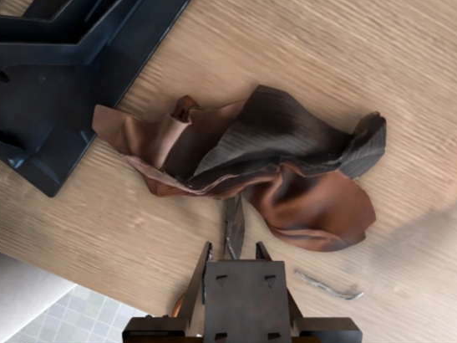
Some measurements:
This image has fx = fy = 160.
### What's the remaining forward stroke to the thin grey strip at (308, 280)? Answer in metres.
That'd be 0.015 m.

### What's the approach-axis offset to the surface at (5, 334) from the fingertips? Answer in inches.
Roughly 1.6 in ahead of the tips.

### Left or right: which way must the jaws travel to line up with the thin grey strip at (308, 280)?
Right for the thin grey strip at (308, 280).

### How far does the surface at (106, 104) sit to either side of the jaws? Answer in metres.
0.125 m left to line up with the surface at (106, 104).

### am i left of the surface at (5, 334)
No

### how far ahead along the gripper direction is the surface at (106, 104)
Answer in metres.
0.014 m ahead.

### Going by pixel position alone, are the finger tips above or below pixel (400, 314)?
The finger tips appear above pixel (400, 314) in the camera image.

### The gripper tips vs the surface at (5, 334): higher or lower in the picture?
In the picture, the gripper tips appear higher than the surface at (5, 334).

